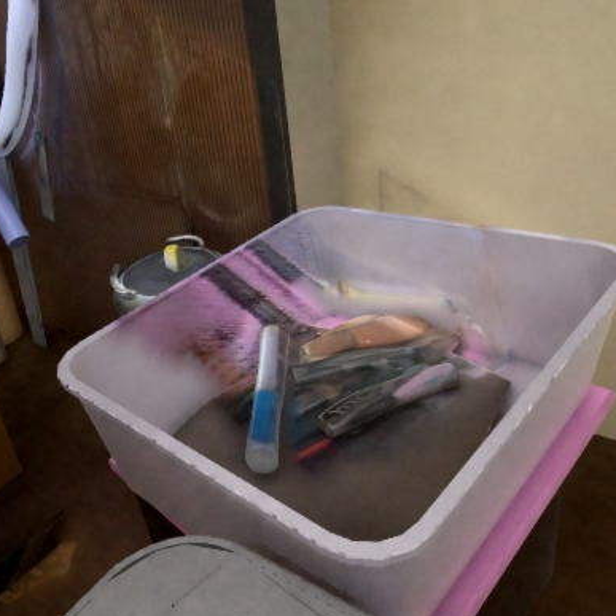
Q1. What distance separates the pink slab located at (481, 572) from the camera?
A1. 36.5 cm

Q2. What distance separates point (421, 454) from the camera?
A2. 42.1 cm

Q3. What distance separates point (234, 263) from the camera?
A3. 50.8 cm

